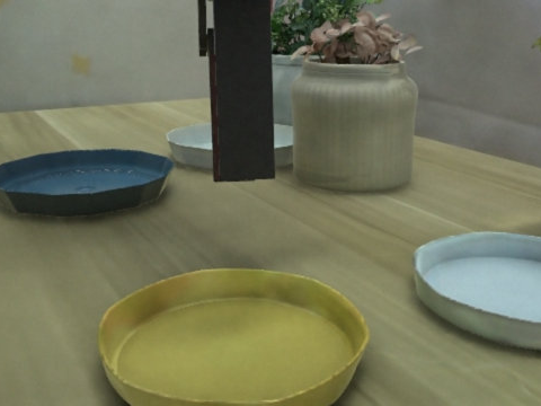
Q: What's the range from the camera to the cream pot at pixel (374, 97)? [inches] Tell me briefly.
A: Roughly 18.0 in.
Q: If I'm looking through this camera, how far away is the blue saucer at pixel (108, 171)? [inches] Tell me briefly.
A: Its depth is about 21.0 in.
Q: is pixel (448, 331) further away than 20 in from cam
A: no
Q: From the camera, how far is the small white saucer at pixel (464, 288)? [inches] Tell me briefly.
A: Its depth is about 12.4 in.
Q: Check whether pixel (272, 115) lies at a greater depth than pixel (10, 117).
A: no
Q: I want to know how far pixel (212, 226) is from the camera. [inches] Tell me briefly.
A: It's about 16.1 in away.
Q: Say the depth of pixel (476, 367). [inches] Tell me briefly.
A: Its depth is about 9.8 in.
